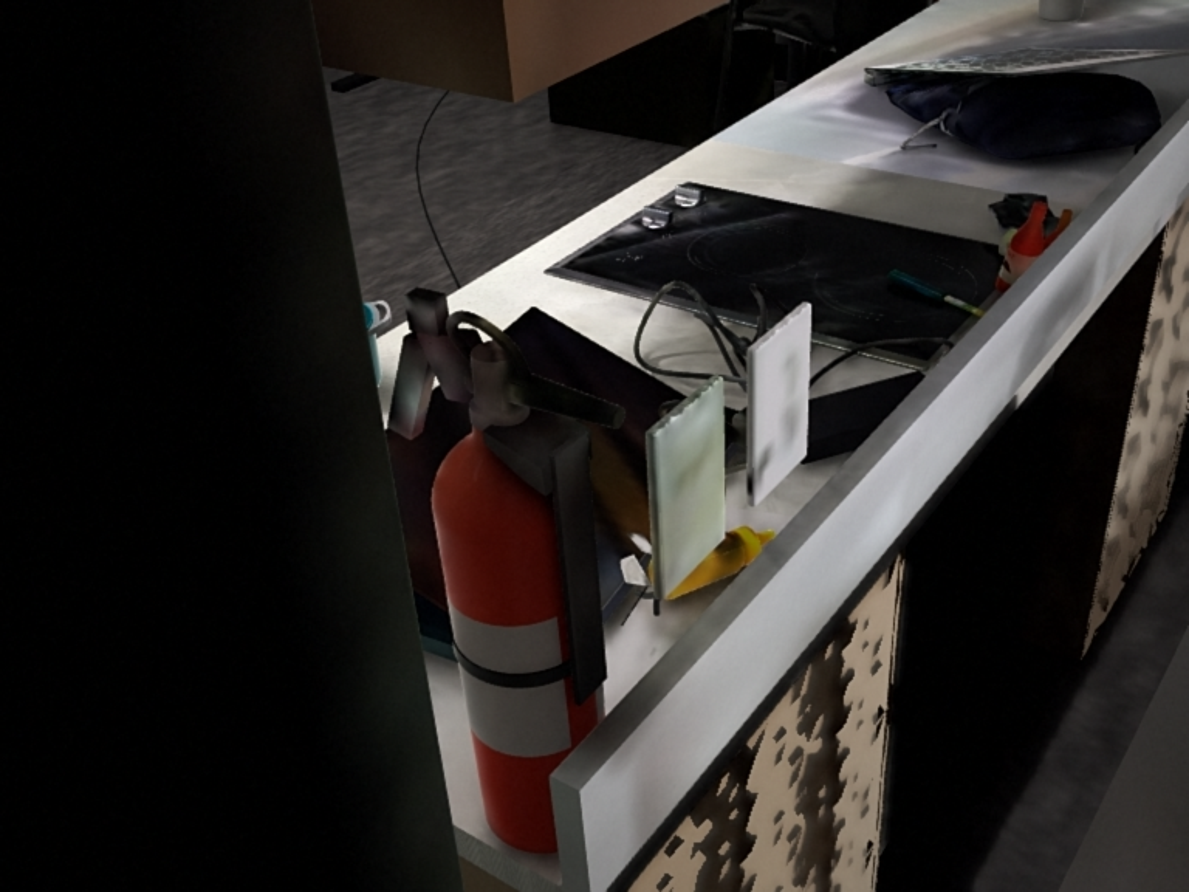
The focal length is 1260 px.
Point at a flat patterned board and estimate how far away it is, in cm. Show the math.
Pixel: (1079, 59)
Edge pixels: (863, 81), (1124, 49)
Size in pixels = √((1124 - 863)² + (81 - 49)²) = 263 px
Actual size ≈ 38.5 cm
Distance from the camera = focal length × actual size / size in pixels = 1260 × 38.5 / 263 = 184.4 cm
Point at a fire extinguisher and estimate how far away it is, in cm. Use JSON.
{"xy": [531, 635], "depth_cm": 69.1}
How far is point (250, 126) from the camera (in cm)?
40.7
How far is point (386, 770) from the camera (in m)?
0.577
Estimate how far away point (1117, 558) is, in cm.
198.4
